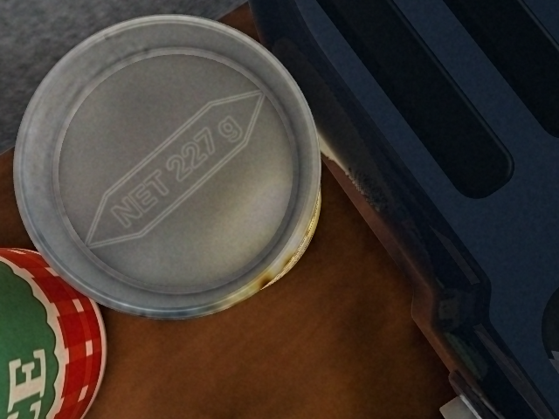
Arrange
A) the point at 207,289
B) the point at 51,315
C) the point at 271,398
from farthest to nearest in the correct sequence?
1. the point at 271,398
2. the point at 51,315
3. the point at 207,289

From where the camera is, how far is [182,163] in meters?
0.116

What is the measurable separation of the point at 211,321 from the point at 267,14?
9.0 cm

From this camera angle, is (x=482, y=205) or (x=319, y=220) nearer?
(x=482, y=205)

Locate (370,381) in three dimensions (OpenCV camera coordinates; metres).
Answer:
(0.027, 0.051, 0.154)

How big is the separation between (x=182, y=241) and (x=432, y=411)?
0.301 feet

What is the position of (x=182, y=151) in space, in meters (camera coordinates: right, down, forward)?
(-0.022, -0.013, 0.116)

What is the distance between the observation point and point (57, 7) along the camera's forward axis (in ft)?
0.471

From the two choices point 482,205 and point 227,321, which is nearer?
point 482,205

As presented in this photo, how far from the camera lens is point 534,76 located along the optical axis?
4.53 inches

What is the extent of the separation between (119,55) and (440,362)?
4.74 inches

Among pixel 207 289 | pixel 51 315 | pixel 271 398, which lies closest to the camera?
pixel 207 289

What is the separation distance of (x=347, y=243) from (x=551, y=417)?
0.228 ft

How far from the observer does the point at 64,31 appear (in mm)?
154

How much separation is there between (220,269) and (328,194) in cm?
5.7

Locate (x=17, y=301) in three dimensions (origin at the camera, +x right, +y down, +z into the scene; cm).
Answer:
(-6.3, 2.2, 12.5)

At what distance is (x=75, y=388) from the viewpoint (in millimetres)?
142

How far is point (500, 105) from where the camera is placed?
0.383 ft

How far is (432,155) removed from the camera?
0.384ft

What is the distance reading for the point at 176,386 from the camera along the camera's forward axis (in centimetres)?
15.9

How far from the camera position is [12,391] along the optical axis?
0.113 meters

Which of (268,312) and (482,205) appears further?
(268,312)
